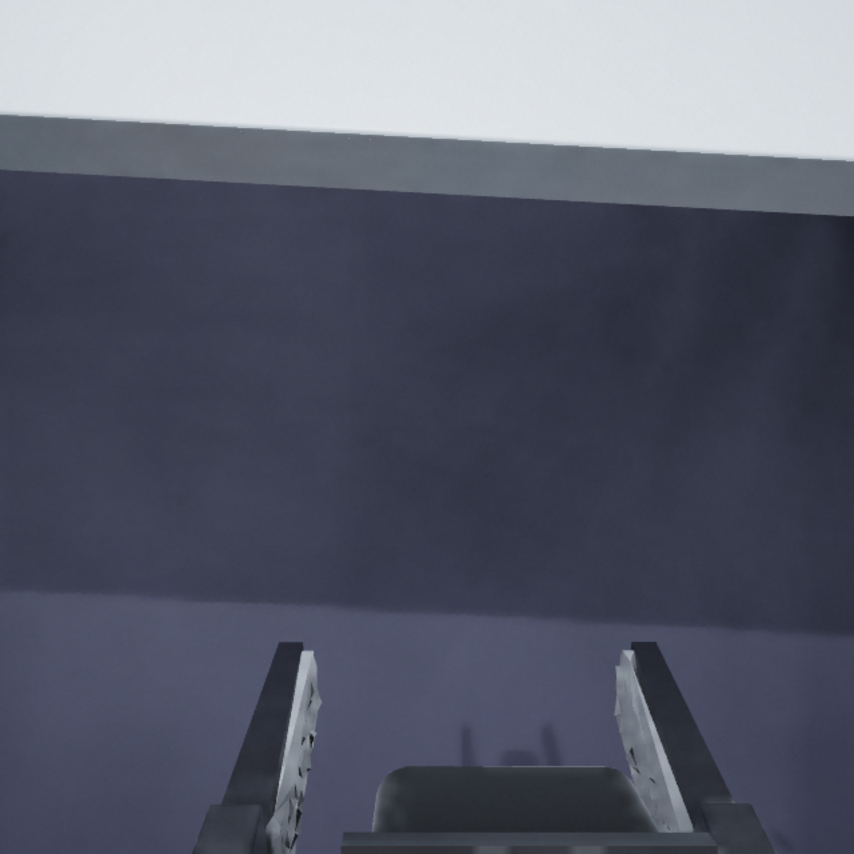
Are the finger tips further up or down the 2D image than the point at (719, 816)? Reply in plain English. The finger tips are further up in the 2D image.
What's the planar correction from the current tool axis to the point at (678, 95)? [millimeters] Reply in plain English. Move the gripper 34 mm right and 99 mm up.
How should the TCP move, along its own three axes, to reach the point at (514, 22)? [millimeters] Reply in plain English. Measured from the fingertips in the end effector's frame, the point at (514, 22) lies 7 mm right, 110 mm up and 34 mm forward.
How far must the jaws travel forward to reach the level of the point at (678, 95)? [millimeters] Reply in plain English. 28 mm from the fingertips.
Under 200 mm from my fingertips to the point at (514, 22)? Yep
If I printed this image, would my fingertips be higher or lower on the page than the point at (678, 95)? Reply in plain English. In the image, the fingertips appear lower than the point at (678, 95).
